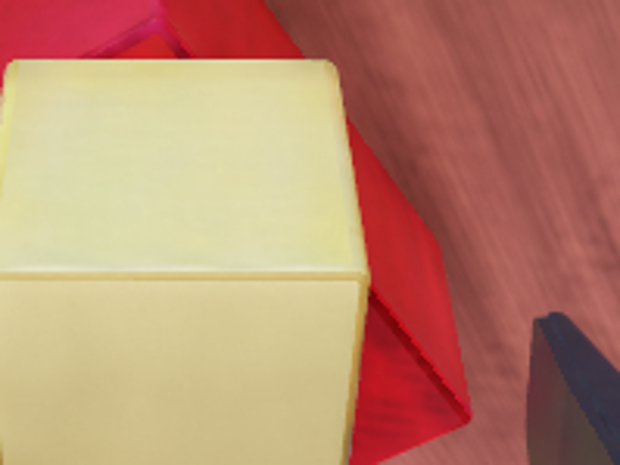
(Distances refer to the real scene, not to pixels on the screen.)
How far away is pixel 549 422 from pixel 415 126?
5.5 cm

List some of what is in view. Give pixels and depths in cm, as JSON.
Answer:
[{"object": "yellow rectangular block", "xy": [244, 304], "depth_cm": 11.9}]

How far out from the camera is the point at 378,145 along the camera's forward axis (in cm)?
18.3

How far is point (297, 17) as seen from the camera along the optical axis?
17.2cm

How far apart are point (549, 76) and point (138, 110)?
63mm

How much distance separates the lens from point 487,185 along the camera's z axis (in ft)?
0.618

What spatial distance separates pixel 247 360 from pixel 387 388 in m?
0.046

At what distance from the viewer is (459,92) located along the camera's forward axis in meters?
0.180

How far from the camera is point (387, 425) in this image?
6.70 inches

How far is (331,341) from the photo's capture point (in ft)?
0.399

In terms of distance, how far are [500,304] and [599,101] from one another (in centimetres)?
3.2

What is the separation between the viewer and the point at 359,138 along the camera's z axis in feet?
0.590

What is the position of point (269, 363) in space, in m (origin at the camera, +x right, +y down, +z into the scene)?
(-0.003, 0.010, 0.123)

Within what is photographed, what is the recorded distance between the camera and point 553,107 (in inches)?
7.16

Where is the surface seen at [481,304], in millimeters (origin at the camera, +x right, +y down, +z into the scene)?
(21, 9, 201)
